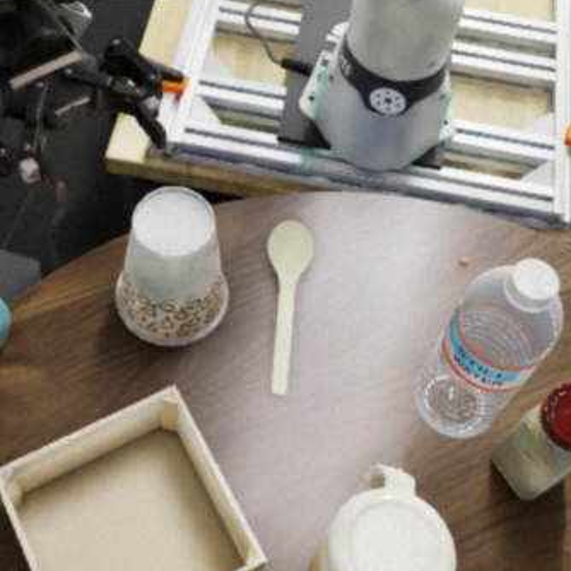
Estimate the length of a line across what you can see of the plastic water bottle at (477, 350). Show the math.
Real size ≈ 6.1 cm
Edge pixels: (444, 328), (524, 381)
Size in the image = √((524 − 444)² + (381 − 328)²) = 96 px
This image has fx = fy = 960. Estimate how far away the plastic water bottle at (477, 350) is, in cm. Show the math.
Depth = focal length × real size ÷ size in the image = 960 × 6.1 ÷ 96 = 61.0 cm
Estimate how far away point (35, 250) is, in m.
1.94
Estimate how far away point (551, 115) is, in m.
1.17
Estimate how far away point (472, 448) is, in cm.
71.5
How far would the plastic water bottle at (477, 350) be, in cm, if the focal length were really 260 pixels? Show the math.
Depth = focal length × real size ÷ size in the image = 260 × 6.1 ÷ 96 = 16.5 cm
